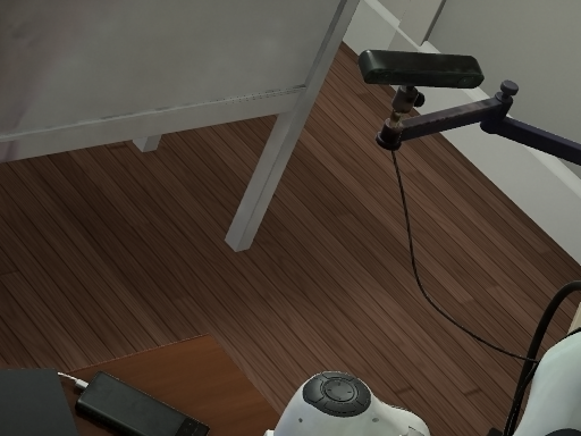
1. How far away does the point at [510, 433] sit from the point where this was shot in centimeters?
294 centimetres
2. Distance of the black phone at [127, 414] from the lens in centimeters?
205 centimetres
3. How far is the point at [513, 125] from me, looking through this camera in centimeters?
226 centimetres
4. What is the direct line distance between the point at [139, 199] and the point at [117, 301] in centimeters?
39 centimetres
5. The point at [192, 361] and the point at [308, 311]: which is further from the camera?
the point at [308, 311]
6. Next, the distance between the point at [225, 269] and the black phone at [127, 414]. (in centimeters)
163 centimetres
7. The point at [225, 269] is how far from the camera in centimeters?
368 centimetres
8. How far does the point at [139, 199] lie from the point of view of this shot in centimeters?
377 centimetres
